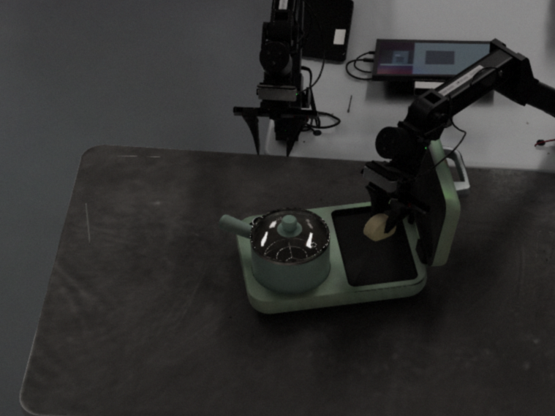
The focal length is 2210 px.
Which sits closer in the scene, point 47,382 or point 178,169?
point 47,382

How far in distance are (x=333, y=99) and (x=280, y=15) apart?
0.410 metres

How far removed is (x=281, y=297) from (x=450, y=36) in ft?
3.128

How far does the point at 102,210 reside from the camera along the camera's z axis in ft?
15.221

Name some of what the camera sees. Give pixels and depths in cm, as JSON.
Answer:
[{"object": "glass pot lid", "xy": [307, 230], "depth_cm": 433.9}, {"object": "small green pot", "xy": [313, 272], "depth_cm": 433.3}, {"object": "smooth cream white bun", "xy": [376, 226], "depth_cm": 431.0}]

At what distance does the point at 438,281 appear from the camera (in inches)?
175.29

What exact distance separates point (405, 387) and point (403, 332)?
0.486 feet

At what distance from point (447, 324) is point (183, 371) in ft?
1.743

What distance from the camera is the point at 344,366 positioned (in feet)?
14.049

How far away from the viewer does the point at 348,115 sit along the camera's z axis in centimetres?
484.0

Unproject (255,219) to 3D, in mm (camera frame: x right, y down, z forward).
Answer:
(-45, 24, 4492)

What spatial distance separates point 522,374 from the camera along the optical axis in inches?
167.44

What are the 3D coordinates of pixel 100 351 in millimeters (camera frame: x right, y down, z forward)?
(-346, 281, 4331)

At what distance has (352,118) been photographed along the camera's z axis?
4.831 m

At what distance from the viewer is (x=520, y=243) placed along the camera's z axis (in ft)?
14.854

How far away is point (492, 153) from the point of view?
473.5 centimetres

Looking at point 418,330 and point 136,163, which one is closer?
point 418,330

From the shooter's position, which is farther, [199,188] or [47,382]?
[199,188]
